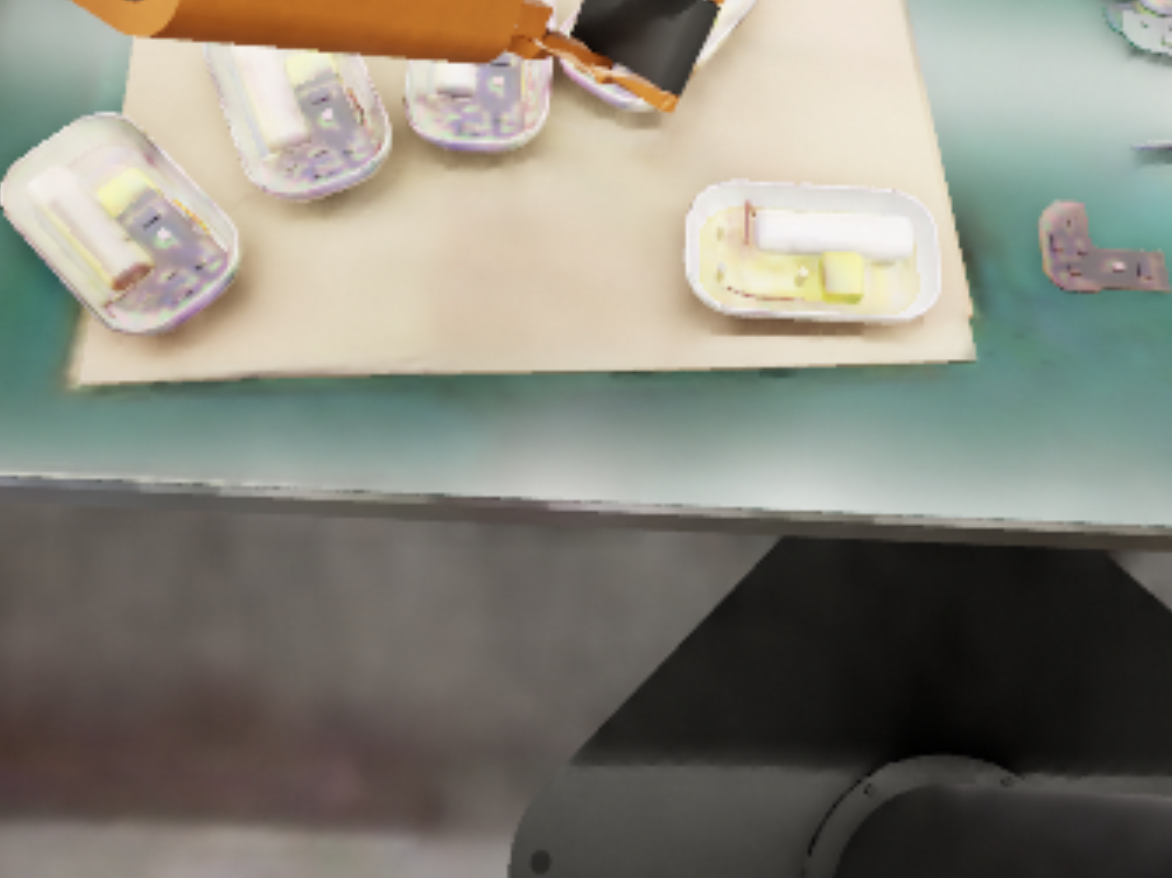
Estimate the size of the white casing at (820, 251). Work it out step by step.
Physical size ≈ 8.8 cm
Edges: (686, 251), (937, 251)
Size in pixels = 937 − 686 = 251 px
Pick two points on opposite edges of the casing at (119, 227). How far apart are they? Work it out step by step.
Physical size ≈ 5.3 cm
Edges: (65, 282), (180, 167)
Size in pixels = √((180 − 65)² + (282 − 167)²) = 163 px
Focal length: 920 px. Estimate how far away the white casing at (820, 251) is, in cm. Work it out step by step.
Depth = focal length × physical size / size in pixels = 920 × 8.8 / 251 = 32.3 cm
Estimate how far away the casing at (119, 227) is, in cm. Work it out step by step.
Depth = focal length × physical size / size in pixels = 920 × 5.3 / 163 = 29.9 cm
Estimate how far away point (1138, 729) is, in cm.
61.0
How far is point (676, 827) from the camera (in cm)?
57.3
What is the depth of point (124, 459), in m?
0.291
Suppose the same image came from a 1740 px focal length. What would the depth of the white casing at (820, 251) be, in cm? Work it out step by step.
Depth = focal length × physical size / size in pixels = 1740 × 8.8 / 251 = 61.0 cm
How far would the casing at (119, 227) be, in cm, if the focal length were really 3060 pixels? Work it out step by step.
Depth = focal length × physical size / size in pixels = 3060 × 5.3 / 163 = 99.5 cm
